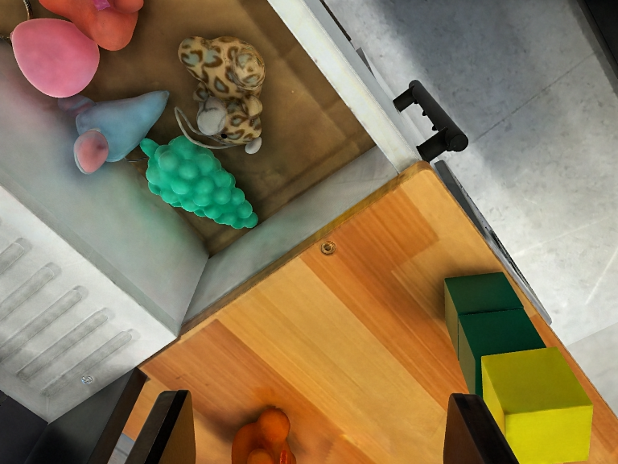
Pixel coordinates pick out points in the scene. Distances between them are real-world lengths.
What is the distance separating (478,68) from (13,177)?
0.683 metres

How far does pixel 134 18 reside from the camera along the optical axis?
0.262 m

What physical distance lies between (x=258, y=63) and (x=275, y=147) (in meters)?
0.068

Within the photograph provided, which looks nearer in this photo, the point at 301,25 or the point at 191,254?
the point at 301,25

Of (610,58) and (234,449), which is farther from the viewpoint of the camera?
(610,58)

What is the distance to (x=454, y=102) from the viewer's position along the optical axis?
0.765 meters

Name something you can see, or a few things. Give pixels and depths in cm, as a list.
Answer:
- pink toy (76, 60): 25.7 cm
- green block (483, 292): 22.8 cm
- light blue plush toy (121, 131): 29.0 cm
- green bumpy toy (201, 184): 29.4 cm
- leopard print plush toy (240, 76): 24.7 cm

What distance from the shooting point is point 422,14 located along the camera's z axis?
0.707 meters

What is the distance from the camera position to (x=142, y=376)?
10.96 inches

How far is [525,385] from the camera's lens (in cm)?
17.4

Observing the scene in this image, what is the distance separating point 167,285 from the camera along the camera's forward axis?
289 mm

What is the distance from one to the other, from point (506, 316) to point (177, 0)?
0.776 ft

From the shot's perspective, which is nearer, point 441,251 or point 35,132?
point 441,251

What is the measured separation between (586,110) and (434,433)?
669mm

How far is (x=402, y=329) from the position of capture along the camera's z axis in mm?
260

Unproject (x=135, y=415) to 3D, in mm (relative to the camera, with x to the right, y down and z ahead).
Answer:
(-107, 113, 298)

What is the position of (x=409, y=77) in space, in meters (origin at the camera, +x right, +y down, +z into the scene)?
(0.156, -0.239, 0.750)

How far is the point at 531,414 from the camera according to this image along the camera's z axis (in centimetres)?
16.5
